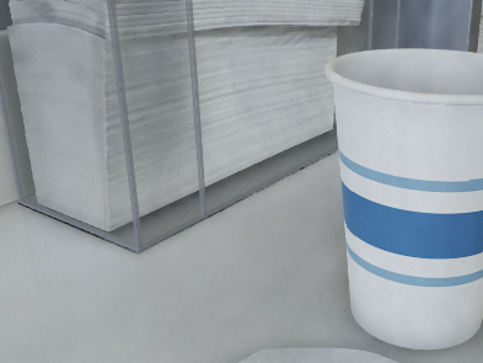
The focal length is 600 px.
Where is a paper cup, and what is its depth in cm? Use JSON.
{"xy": [402, 234], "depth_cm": 23.1}
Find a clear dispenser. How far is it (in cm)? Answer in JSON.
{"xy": [134, 96], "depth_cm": 30.2}
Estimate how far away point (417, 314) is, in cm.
24.6
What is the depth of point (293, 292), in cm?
29.4
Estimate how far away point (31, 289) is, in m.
0.29
